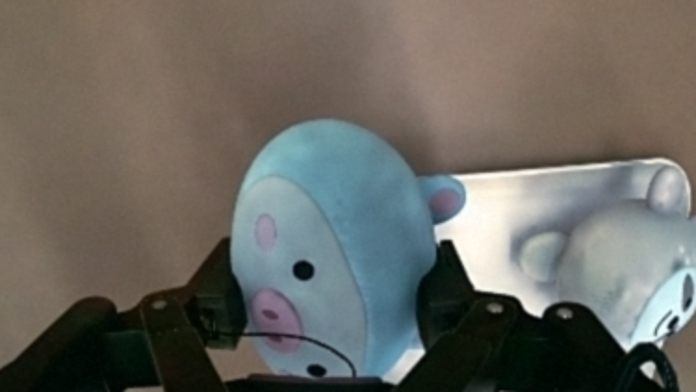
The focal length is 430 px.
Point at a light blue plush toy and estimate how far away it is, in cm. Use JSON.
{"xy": [297, 261], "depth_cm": 11.5}
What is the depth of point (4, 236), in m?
0.243
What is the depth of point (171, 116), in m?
0.232
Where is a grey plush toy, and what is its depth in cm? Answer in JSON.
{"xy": [650, 248], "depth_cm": 17.0}
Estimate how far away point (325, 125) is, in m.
0.136
